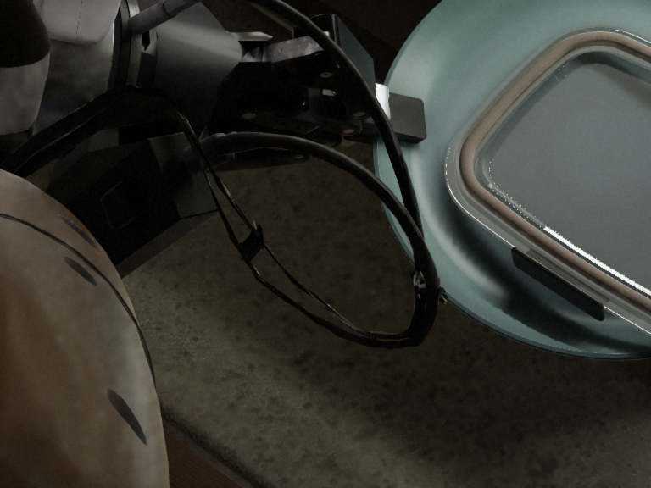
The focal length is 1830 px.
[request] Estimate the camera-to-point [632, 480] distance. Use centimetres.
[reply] 110.6cm
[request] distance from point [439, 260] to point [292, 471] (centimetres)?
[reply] 31.8cm
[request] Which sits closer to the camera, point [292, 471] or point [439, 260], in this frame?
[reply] point [439, 260]
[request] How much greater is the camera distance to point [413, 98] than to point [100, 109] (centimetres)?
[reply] 23.4cm
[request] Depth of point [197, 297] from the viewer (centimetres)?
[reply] 119.0cm
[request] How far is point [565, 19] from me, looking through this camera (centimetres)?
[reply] 90.5cm
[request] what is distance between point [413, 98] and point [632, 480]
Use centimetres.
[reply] 34.3cm
